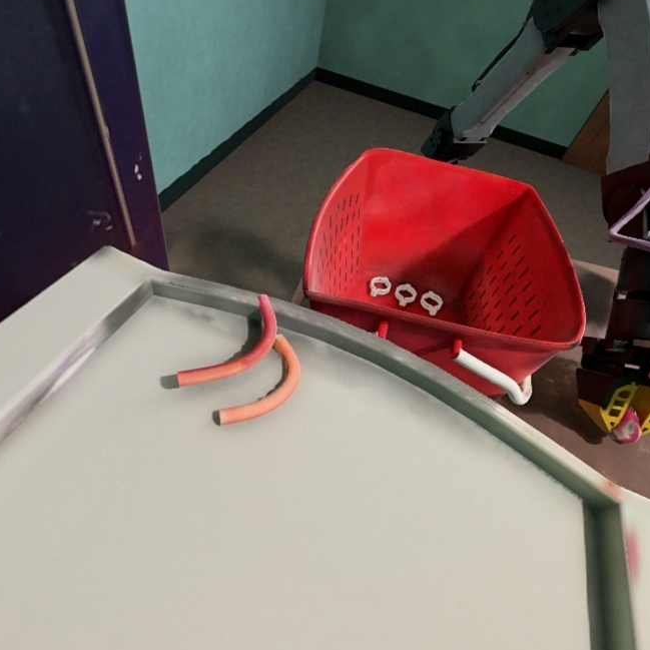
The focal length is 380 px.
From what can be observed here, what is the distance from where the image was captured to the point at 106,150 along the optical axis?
0.970 feet

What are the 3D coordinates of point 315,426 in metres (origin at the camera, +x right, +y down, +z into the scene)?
(-0.004, 0.041, 0.155)

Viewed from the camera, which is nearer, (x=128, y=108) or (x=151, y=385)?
(x=151, y=385)

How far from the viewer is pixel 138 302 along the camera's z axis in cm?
17.0

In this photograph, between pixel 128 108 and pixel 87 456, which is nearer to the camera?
pixel 87 456

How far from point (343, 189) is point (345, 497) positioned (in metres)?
0.345

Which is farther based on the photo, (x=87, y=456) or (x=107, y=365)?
(x=107, y=365)

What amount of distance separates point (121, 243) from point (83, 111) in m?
0.118

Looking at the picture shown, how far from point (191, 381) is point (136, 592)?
6.5 cm

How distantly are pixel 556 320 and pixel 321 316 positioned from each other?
24.5 centimetres

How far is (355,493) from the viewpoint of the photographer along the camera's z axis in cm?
14.2

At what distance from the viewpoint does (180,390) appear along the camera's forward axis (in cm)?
15.3

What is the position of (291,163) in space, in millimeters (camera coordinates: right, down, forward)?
(-173, -850, 1989)

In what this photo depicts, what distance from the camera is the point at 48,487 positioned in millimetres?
124

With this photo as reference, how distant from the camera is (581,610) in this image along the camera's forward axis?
0.133m

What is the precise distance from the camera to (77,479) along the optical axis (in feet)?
0.417

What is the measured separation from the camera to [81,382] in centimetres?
14.7
